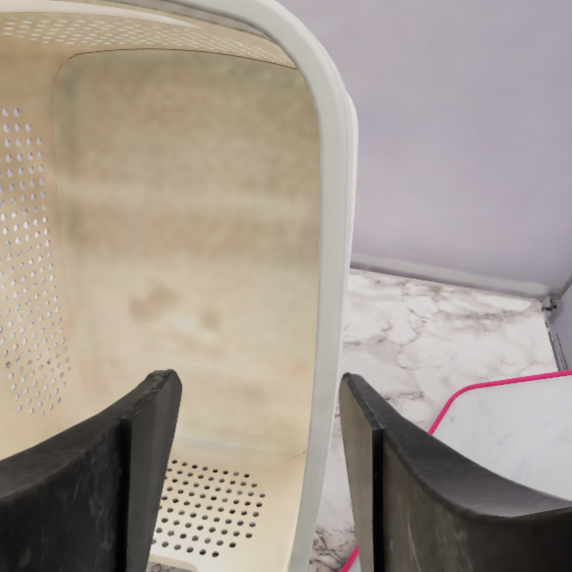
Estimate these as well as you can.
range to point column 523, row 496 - 63 millimeters.
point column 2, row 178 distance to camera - 342 millimeters.
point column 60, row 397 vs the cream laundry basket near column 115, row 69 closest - The cream laundry basket near column 115, row 69.
